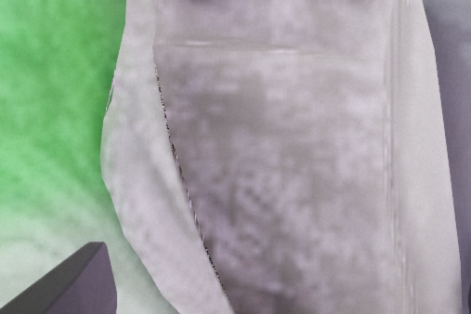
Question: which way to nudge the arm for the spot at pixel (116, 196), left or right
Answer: Left

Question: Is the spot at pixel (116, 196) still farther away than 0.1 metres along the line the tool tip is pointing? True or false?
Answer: False

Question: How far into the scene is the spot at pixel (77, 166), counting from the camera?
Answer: Roughly 0.213 metres

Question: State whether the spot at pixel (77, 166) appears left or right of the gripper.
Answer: Left

